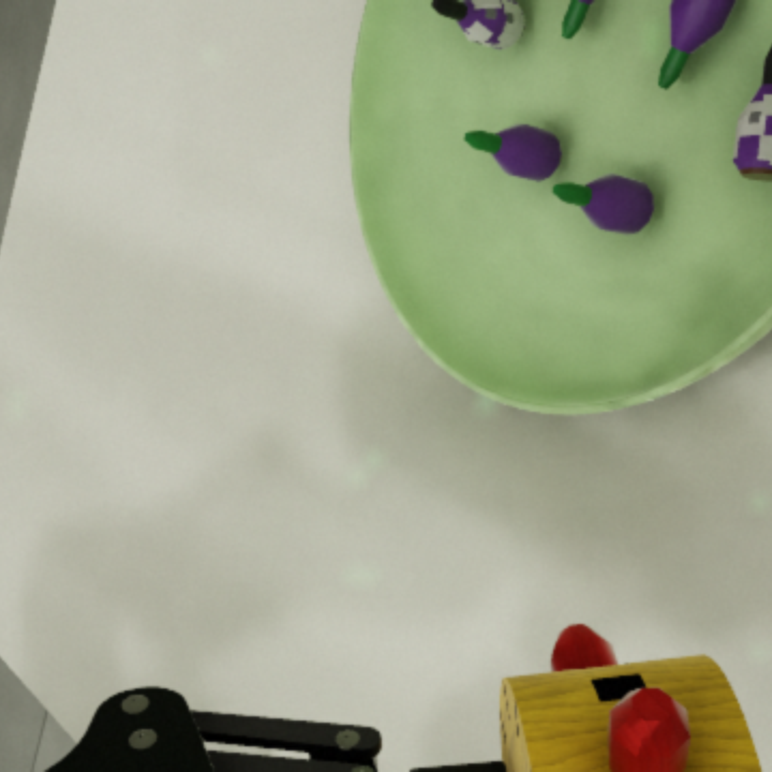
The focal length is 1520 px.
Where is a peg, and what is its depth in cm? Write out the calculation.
Pixel: (659, 732)
Endpoints: (609, 730), (689, 730)
Size in the image = 689 - 609 = 80 px
Actual size ≈ 1.2 cm
Depth = focal length * actual size / size in the image = 1520 * 1.2 / 80 = 22.8 cm
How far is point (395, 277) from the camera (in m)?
0.469
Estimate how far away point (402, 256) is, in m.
0.475
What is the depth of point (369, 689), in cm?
50.1
